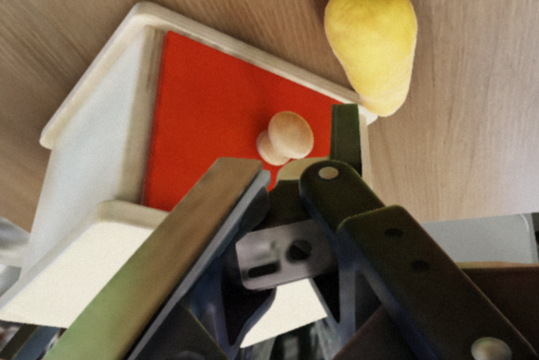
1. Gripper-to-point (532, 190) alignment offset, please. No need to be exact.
right 5 inches, then down 7 inches
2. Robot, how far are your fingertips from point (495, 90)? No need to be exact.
7 inches
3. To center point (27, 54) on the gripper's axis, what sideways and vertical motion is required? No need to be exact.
left 7 inches, then down 1 inch
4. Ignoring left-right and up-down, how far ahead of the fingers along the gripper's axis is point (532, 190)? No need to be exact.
10 inches
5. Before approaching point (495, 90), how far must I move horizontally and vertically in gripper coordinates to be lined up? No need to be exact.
right 2 inches, then down 2 inches
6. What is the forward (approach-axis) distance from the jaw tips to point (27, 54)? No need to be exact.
5 inches
